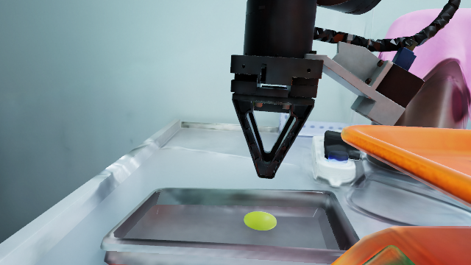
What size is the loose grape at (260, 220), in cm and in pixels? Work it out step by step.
True span ≈ 3.1 cm
Opposite edges: (244, 220), (276, 220)
Span in pixels = 276 − 244 = 32 px
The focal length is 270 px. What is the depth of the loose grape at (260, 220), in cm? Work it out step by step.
Distance = focal length × true span / span in pixels = 270 × 3.1 / 32 = 26.2 cm
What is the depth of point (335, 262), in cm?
13.2
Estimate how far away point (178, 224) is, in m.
0.267
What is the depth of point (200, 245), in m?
0.196
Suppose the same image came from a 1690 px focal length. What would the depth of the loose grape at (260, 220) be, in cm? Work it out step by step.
Distance = focal length × true span / span in pixels = 1690 × 3.1 / 32 = 163.7 cm
